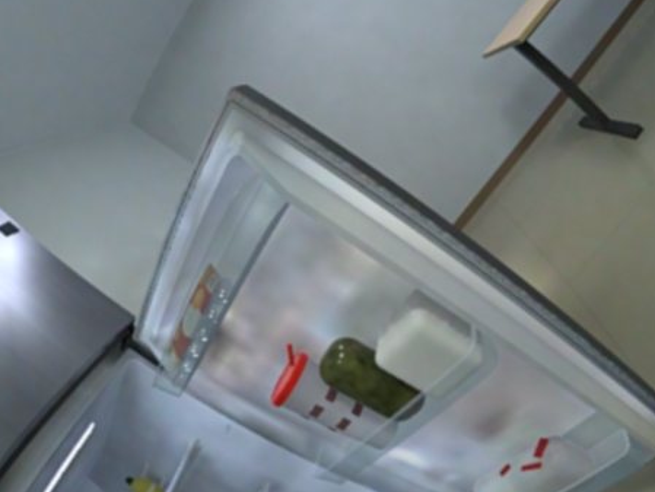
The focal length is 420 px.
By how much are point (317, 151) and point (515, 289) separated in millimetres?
331

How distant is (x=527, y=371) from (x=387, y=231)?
352mm

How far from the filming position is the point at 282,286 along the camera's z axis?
0.65m

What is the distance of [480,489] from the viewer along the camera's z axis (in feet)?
2.29

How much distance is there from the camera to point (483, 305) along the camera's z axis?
536 millimetres

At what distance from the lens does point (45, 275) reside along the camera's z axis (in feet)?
2.39

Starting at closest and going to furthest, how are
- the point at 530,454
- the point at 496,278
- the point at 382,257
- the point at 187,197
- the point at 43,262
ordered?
the point at 382,257
the point at 496,278
the point at 187,197
the point at 530,454
the point at 43,262

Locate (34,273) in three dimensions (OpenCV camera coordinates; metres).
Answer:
(-0.602, 0.040, 0.708)

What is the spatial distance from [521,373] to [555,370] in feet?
0.35

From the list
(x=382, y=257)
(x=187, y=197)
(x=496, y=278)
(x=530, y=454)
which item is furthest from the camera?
(x=530, y=454)

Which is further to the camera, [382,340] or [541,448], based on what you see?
[541,448]

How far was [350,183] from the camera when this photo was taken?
52.7cm

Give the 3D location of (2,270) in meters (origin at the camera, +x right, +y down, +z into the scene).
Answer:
(-0.647, 0.030, 0.653)

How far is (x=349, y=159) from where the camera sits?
53.8 centimetres

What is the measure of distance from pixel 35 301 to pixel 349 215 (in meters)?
0.62

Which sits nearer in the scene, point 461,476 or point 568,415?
point 568,415

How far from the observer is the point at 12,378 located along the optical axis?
0.51 meters

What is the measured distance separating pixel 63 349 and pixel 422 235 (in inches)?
24.67

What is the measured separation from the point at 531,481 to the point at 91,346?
2.777ft

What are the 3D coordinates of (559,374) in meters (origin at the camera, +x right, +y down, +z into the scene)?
(0.336, 0.185, 0.519)

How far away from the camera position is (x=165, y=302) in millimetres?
668

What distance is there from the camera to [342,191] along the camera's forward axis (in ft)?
1.76
